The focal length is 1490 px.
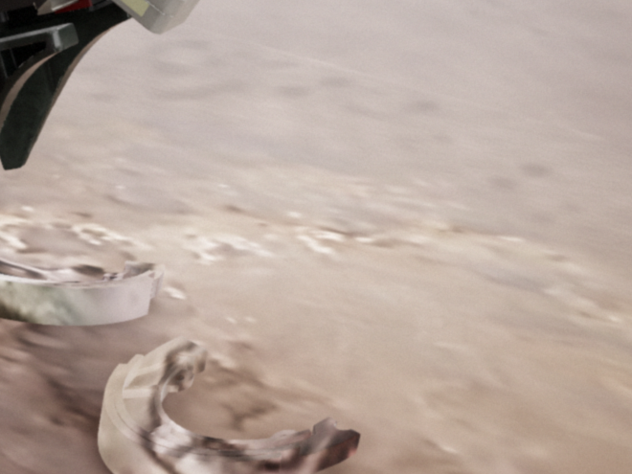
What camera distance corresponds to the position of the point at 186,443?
726 millimetres

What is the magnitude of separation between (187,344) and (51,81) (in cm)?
16.1

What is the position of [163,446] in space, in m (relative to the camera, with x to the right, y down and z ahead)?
(-0.072, 0.099, 0.703)

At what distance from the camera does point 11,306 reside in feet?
2.728

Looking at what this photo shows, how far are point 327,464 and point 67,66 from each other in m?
0.258

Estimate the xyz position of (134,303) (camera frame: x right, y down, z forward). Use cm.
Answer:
(-10.4, 3.8, 85.8)

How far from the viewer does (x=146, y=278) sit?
86.0 cm

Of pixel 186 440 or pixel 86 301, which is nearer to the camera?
pixel 186 440

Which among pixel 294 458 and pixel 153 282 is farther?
pixel 153 282

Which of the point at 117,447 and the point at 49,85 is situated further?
the point at 49,85

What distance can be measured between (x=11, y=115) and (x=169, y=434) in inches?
8.40

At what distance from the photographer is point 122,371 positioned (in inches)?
29.85

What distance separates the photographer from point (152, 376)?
0.779 m

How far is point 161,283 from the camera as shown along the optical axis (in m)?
0.887

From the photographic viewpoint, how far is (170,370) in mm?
781

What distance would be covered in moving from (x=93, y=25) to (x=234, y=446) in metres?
0.240

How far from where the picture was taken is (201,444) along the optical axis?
2.385 feet
